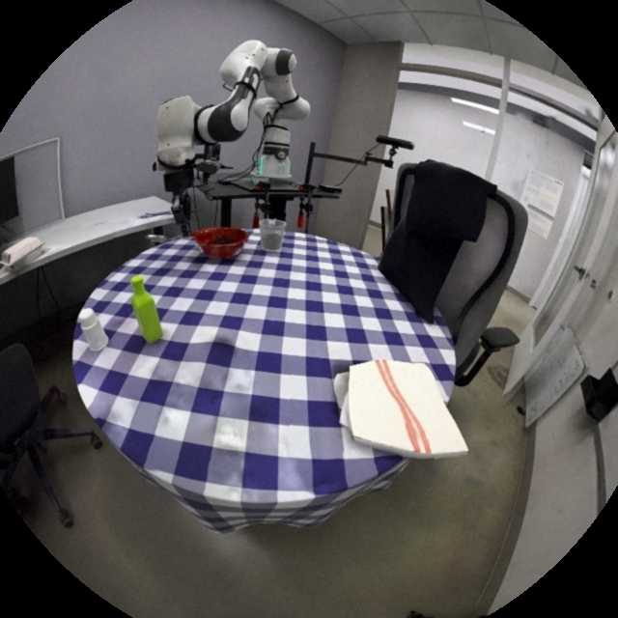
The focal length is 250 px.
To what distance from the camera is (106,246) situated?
1.29m

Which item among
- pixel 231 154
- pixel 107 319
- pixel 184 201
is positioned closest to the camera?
pixel 107 319

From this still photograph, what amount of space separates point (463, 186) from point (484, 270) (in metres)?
0.26

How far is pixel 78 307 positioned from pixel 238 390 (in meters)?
1.86

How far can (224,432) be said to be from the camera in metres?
0.27

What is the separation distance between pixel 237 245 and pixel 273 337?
33.3 cm

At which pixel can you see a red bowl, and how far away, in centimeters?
(225,251), 62.6 centimeters

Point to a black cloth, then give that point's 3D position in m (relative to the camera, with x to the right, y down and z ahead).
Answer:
[416,273], at (0.276, -0.090, 0.583)

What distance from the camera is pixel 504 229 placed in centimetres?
47.5

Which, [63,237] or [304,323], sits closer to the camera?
[304,323]

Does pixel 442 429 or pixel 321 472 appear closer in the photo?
pixel 321 472

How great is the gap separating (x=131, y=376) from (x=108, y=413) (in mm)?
75

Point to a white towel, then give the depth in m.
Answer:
(409, 419), 0.290 m

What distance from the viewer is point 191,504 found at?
8.72 inches

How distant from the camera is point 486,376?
1.46 metres

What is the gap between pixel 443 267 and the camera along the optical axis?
562 mm

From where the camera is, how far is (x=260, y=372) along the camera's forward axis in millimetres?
363

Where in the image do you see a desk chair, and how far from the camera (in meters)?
(95, 437), 0.664 meters

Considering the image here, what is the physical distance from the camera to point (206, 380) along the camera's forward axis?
1.084 feet

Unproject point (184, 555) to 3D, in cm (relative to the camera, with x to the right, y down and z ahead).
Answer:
(-43.7, 86.9, 46.2)

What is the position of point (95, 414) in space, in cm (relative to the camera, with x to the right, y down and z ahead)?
(-30.4, 15.0, 23.0)
